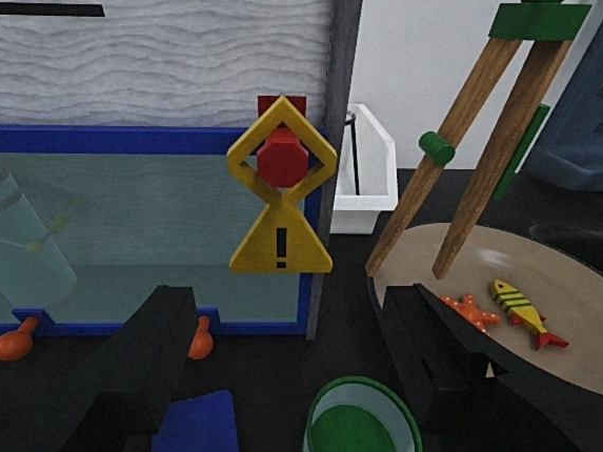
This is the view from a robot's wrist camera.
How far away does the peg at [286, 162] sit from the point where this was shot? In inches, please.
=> Looks like 4.2 inches.
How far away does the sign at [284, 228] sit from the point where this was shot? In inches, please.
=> Looks like 6.0 inches.
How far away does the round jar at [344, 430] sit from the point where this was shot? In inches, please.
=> Looks like 8.0 inches.
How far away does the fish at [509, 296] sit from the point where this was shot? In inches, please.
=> Looks like 10.3 inches.
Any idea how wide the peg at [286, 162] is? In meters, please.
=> Around 0.019 meters, I'd say.
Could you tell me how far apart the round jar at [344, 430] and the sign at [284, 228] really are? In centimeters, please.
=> Somewhere around 15.5 centimeters.
